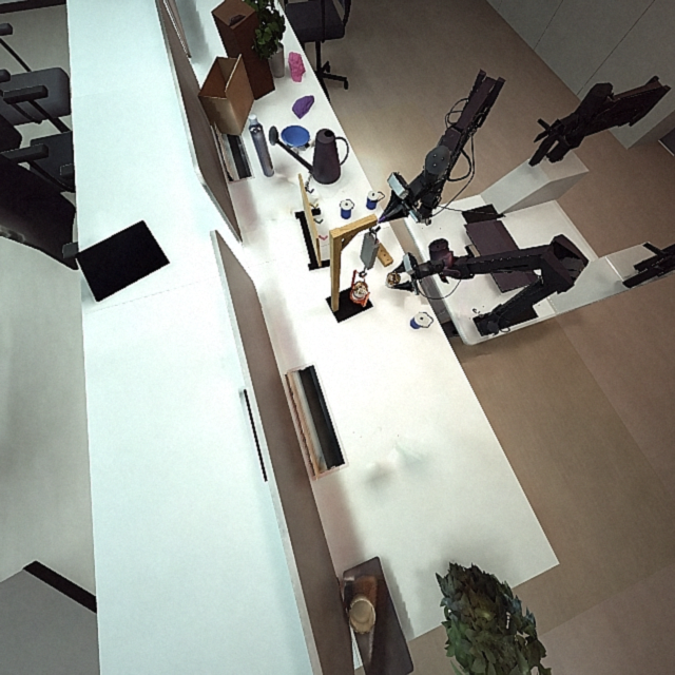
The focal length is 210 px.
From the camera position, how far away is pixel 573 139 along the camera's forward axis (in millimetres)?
844

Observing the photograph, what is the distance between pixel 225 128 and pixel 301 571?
1.81 m

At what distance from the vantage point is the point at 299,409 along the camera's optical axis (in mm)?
750

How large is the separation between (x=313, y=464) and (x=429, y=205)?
113.1cm

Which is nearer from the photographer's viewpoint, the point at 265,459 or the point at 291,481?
the point at 265,459

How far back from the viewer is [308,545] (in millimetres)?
488

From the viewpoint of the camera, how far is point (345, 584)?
611 millimetres

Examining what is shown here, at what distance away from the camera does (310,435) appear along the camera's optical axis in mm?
766

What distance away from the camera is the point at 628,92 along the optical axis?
0.77 m

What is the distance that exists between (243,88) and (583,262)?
169.0 centimetres

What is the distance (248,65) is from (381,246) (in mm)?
1225

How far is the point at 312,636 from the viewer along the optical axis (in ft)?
1.20

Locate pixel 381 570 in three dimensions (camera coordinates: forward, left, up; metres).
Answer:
(0.617, -0.131, -0.694)

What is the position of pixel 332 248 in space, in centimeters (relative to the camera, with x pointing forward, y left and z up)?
(49.2, 1.1, 21.2)

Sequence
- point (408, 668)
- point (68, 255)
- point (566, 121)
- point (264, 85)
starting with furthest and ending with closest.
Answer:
1. point (264, 85)
2. point (68, 255)
3. point (566, 121)
4. point (408, 668)

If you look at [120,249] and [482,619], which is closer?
[482,619]

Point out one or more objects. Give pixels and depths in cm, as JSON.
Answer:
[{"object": "pot plant", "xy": [489, 633], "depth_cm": 43.4}, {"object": "tall carton", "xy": [230, 13], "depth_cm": 99.1}, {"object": "desk mat", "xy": [130, 245], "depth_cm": 94.5}]

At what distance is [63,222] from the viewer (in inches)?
47.50
